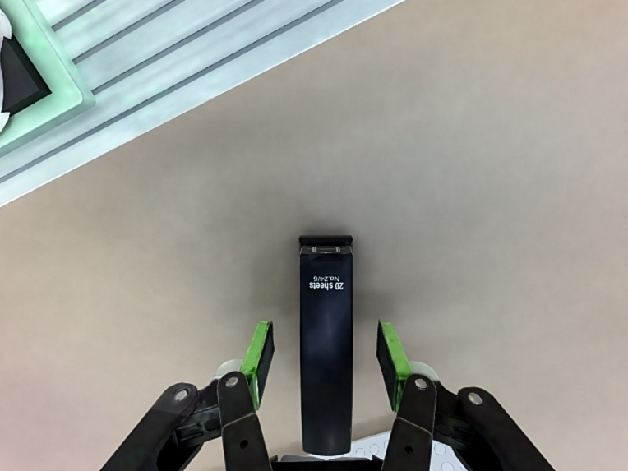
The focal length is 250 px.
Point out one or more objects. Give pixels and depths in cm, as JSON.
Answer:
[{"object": "black stapler", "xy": [330, 409], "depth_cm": 13.3}]

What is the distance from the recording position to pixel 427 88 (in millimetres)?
135

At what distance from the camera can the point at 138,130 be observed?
0.279 m

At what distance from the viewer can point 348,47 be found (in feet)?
0.427

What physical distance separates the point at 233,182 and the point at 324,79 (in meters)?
0.077

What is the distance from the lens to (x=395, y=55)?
13.1 centimetres

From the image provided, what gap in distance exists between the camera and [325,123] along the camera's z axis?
0.465 feet

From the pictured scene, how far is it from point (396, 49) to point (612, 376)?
27.7 cm

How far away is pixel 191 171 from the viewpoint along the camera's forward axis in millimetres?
152

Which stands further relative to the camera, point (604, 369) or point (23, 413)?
point (23, 413)

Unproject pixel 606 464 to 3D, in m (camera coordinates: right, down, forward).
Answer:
(0.251, 0.197, 0.217)

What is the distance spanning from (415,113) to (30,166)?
1.358 ft

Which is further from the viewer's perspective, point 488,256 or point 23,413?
point 23,413

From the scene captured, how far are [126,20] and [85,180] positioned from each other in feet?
0.665

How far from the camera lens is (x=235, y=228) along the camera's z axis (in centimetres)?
16.2

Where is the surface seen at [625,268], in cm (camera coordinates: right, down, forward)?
(20.1, 2.1, 16.2)

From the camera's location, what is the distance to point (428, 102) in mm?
137

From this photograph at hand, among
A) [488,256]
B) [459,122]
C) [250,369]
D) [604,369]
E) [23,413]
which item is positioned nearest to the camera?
[250,369]
